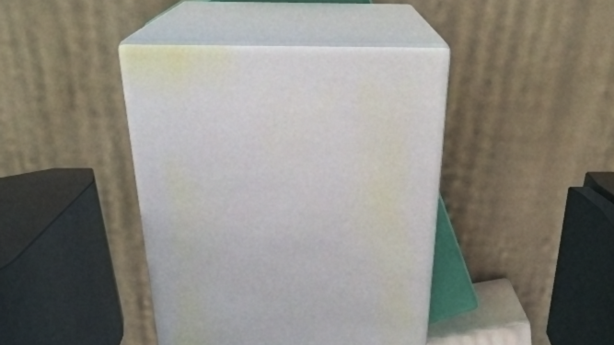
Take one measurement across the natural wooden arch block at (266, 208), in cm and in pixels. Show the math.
Physical span ≈ 3.0 cm
Endpoints: (139, 208), (437, 208)
Span in the image = 437 − 139 = 298 px
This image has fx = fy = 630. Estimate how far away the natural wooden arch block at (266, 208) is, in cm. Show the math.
Distance from the camera = focal length × physical span ÷ span in the image = 630 × 3.0 ÷ 298 = 6.3 cm
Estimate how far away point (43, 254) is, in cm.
5.5
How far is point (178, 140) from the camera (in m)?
0.060
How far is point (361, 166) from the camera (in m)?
0.062
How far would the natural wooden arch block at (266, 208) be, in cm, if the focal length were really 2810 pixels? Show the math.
Distance from the camera = focal length × physical span ÷ span in the image = 2810 × 3.0 ÷ 298 = 28.3 cm
